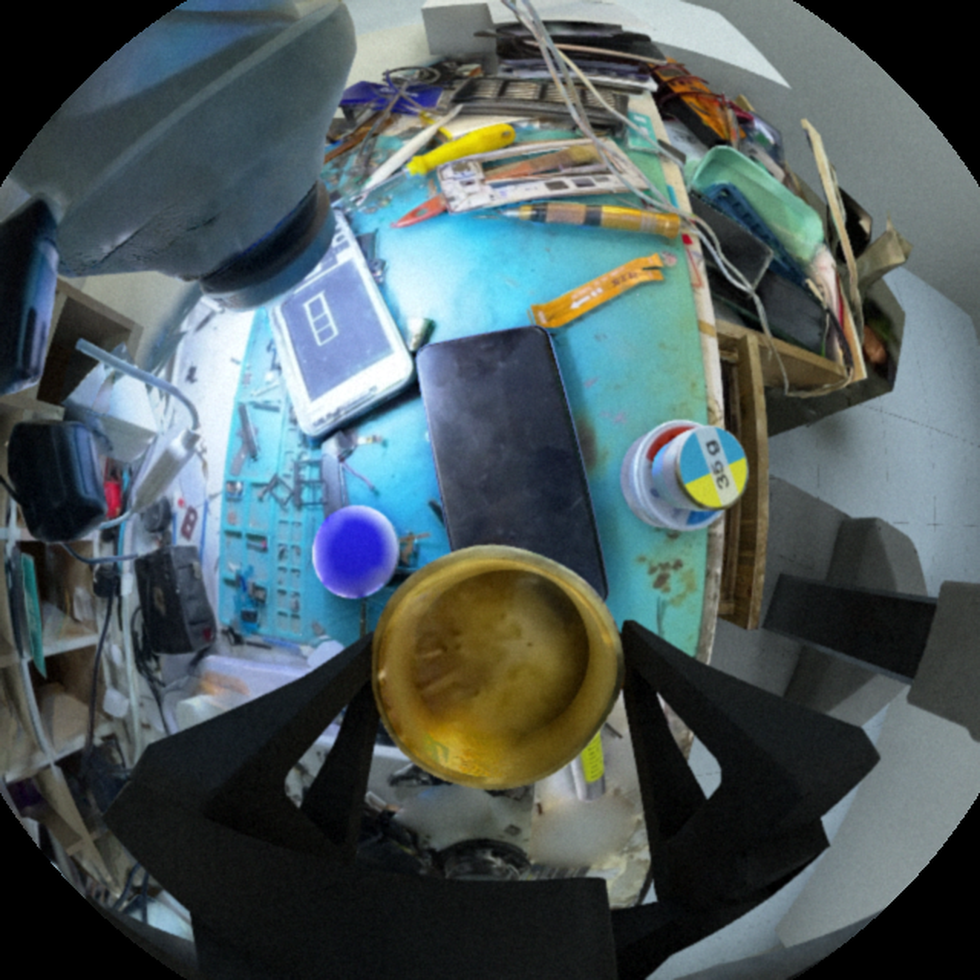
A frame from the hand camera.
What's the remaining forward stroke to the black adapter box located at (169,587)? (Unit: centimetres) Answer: 6.6 cm
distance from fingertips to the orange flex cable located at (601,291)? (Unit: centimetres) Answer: 21.2 cm
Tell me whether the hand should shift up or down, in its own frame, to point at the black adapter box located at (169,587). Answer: down
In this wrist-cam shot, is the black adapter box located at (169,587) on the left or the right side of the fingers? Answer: left
